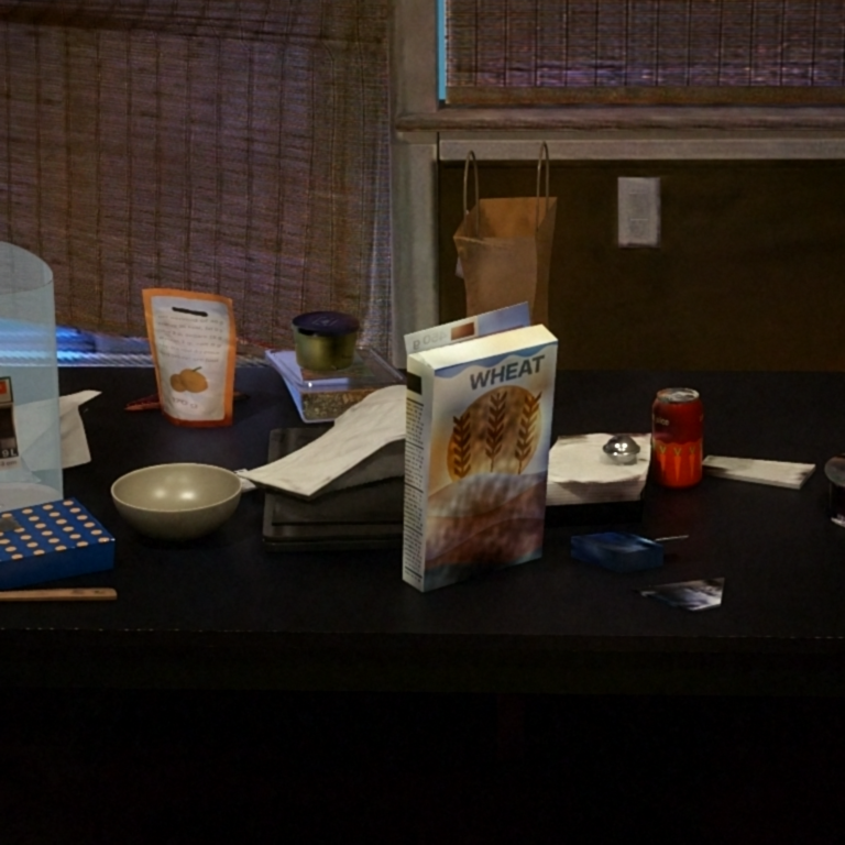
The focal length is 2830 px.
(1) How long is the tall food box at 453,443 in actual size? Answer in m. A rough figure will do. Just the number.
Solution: 0.3
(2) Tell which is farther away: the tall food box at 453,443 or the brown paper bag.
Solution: brown paper bag
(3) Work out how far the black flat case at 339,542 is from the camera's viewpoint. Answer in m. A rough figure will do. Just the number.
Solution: 3.5
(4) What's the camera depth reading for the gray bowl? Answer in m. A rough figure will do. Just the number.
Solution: 3.5
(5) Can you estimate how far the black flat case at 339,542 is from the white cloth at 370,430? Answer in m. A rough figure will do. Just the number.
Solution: 0.2
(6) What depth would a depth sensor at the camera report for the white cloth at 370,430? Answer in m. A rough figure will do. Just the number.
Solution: 3.7
